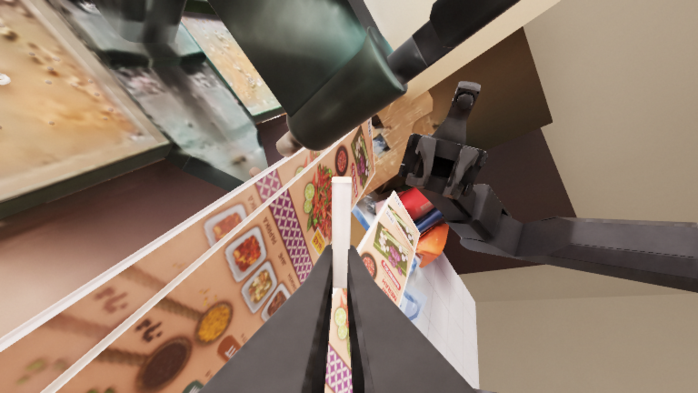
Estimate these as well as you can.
**Nearer to camera: the orange plastic bag at [425, 245], or the food menu card at [407, 229]?**
The food menu card is nearer.

**Is distance camera to pixel [404, 246] smaller than 90 centimetres? True or false?**
True

**does pixel [84, 310] sit closer to the lens than pixel [274, 287] does
True or false?**
True

**which is nearer, pixel [181, 83] or pixel [279, 100]**
Pretty sure it's pixel [279, 100].

**Of pixel [214, 60] and pixel [13, 118], which sits deeper in the scene?**
Pixel [214, 60], by depth.

